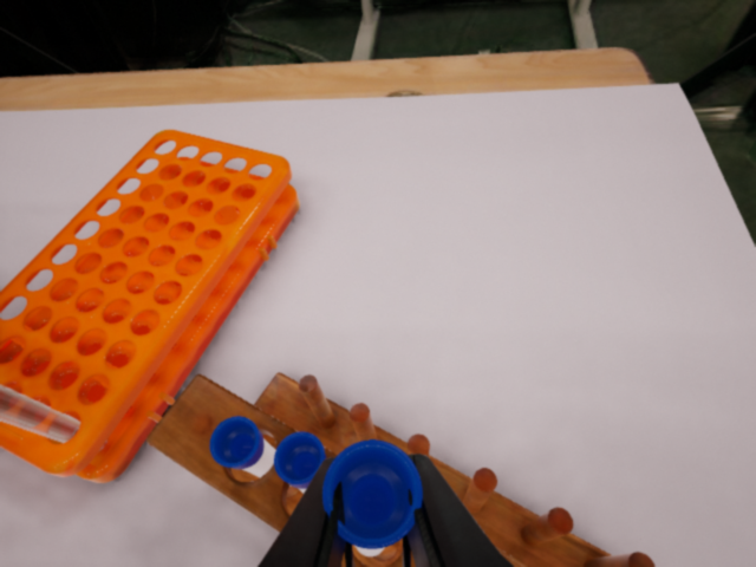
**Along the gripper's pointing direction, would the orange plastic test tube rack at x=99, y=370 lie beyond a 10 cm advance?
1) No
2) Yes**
2)

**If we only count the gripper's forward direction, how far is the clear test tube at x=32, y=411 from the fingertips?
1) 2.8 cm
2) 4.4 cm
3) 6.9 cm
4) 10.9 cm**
4)

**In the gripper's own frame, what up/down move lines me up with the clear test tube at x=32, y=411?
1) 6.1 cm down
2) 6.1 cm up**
1)

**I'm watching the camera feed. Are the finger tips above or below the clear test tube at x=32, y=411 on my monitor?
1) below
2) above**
1)

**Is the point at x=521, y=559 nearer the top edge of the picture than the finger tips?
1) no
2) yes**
1)

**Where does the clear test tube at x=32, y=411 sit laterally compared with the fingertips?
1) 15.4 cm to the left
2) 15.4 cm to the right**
1)

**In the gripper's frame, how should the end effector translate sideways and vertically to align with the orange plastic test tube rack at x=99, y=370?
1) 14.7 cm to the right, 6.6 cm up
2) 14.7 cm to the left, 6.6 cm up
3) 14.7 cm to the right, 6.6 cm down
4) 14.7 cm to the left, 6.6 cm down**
4)

